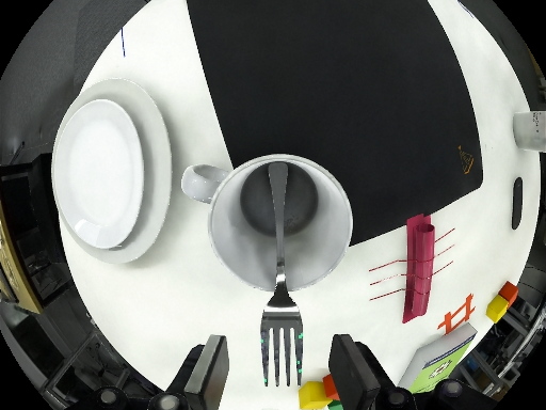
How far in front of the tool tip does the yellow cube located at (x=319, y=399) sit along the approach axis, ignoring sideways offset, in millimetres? 181 millimetres
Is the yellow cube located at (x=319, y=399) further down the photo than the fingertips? Yes
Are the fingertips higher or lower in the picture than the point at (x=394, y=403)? Higher
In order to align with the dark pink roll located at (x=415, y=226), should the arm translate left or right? Right
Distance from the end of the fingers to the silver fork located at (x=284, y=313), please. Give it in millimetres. 40 millimetres
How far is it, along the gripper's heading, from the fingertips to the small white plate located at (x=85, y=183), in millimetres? 120 millimetres
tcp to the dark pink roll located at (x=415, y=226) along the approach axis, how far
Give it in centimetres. 14.7 centimetres
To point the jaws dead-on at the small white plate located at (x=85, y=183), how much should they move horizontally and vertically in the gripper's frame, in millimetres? 257 millimetres to the left; 96 millimetres up
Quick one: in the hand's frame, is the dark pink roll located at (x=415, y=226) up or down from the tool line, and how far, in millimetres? 38 millimetres up
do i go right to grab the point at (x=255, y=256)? No
